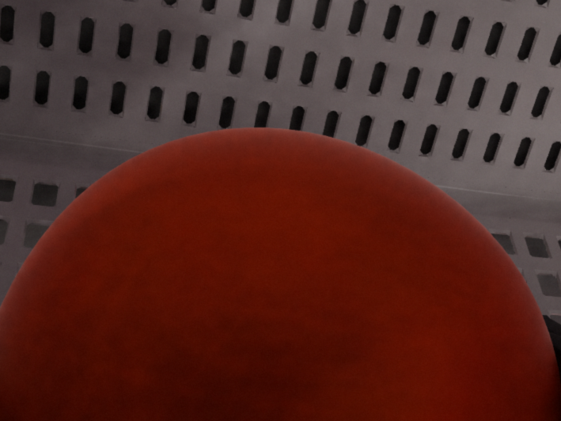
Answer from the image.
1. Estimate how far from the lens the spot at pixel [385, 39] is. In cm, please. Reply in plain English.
The depth is 24.5 cm.
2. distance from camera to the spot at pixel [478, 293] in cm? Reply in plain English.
10.5 cm or so.
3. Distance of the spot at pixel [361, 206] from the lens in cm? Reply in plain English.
The depth is 10.7 cm.
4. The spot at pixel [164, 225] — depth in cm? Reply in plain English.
Around 10.4 cm.
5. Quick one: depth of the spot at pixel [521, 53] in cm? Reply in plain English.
25.9 cm from the camera.
